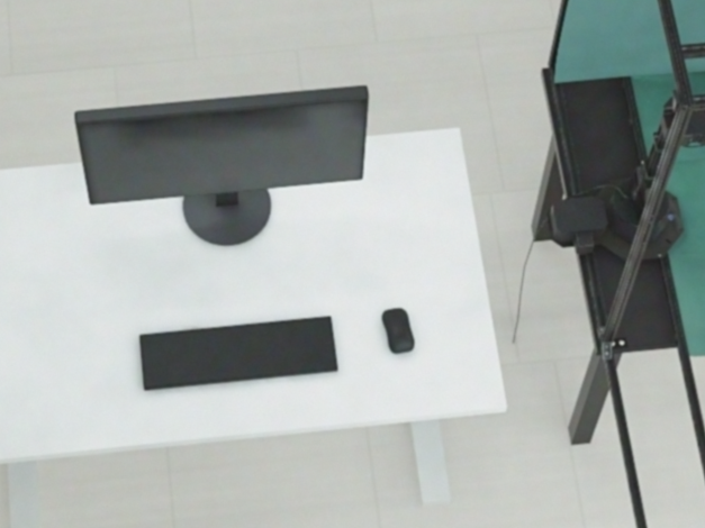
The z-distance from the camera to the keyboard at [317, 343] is 4.45 meters.
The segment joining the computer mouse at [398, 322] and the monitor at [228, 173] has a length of 0.49 meters.
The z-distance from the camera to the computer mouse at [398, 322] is 4.46 meters.
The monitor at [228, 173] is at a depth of 4.40 meters.
